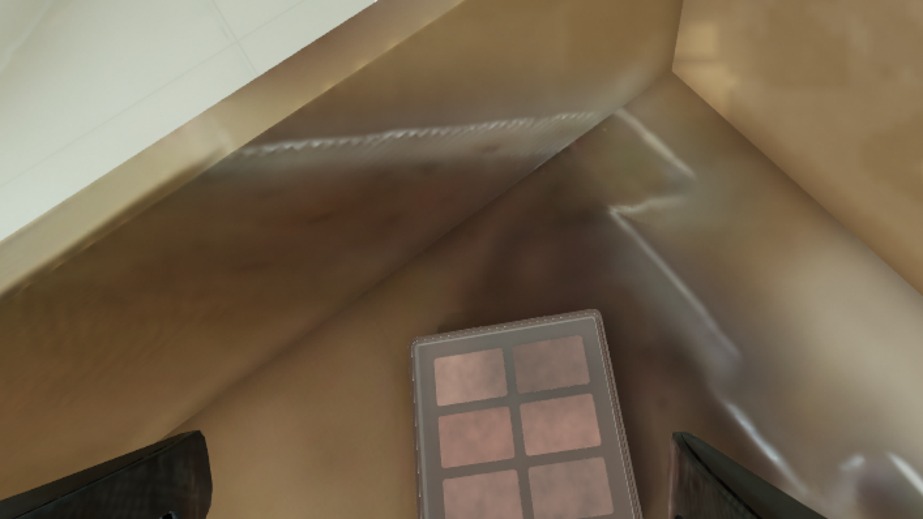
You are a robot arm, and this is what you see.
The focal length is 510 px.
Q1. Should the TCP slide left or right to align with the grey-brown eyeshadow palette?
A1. right

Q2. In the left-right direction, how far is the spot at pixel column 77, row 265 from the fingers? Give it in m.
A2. 0.069 to the left

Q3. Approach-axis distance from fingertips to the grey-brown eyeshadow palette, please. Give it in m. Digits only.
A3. 0.046

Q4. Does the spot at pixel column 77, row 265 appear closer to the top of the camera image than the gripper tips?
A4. yes

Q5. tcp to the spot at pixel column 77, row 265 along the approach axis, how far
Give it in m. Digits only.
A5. 0.019

